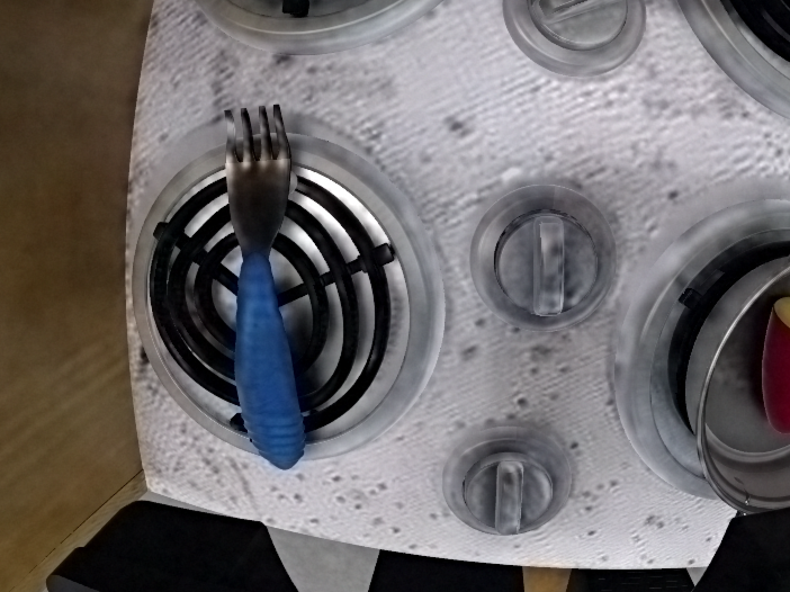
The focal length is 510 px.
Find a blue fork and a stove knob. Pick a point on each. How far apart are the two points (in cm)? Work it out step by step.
Blue fork: pixel (261, 205), depth ≈ 16.2 cm
Stove knob: pixel (550, 270), depth ≈ 16.3 cm
Gap in the image plane ≈ 10.0 cm
Depth gap = 16.3 - 16.2 = 0.1 cm
Distance = √(gap in the image plane² + depth gap²) = √(10.0² + 0.1²) = 10.0 cm
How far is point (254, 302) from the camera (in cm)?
15.5
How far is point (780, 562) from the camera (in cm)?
3.7
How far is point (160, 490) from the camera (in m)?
0.211
